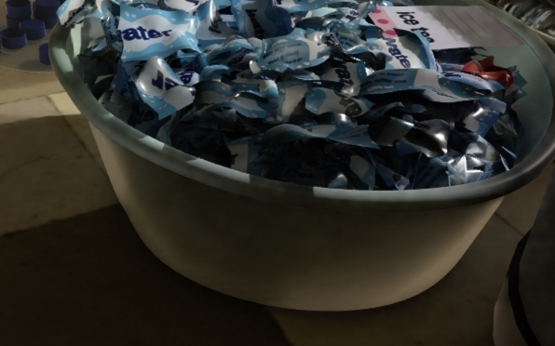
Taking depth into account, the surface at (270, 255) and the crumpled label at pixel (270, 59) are 14.4 centimetres apart.
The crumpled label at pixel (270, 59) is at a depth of 61.4 centimetres.
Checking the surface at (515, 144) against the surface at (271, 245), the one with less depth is the surface at (271, 245).
